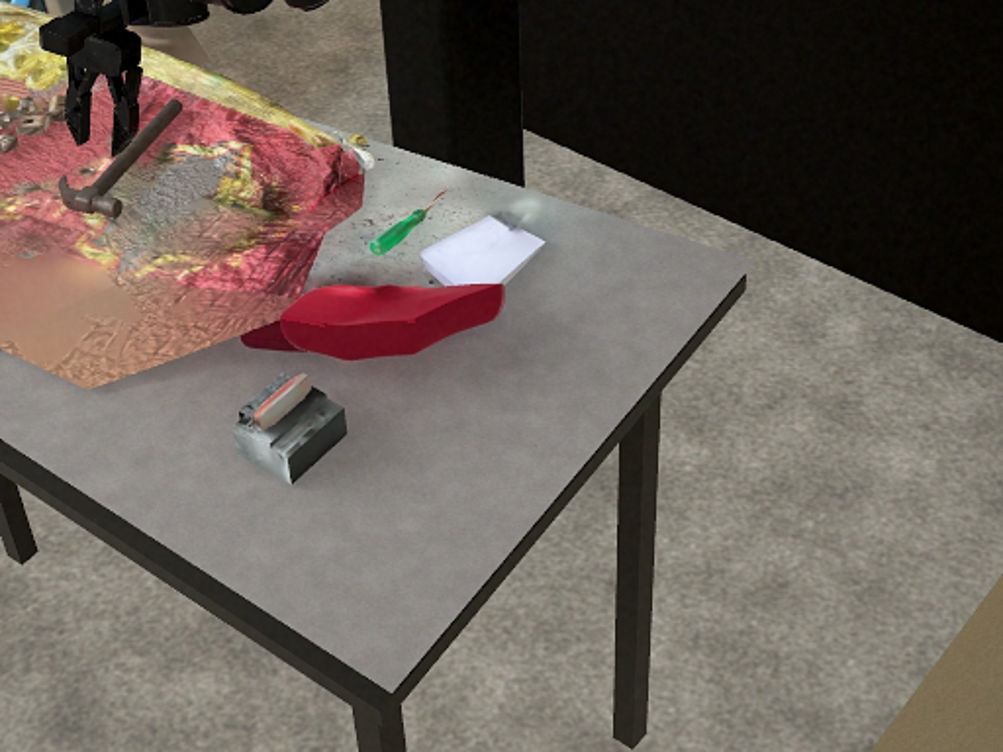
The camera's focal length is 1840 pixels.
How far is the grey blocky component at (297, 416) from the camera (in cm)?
215.3
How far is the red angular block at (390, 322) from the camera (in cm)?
231.9
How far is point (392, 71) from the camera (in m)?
2.95
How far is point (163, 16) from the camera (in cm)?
235.0
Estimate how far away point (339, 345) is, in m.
2.25
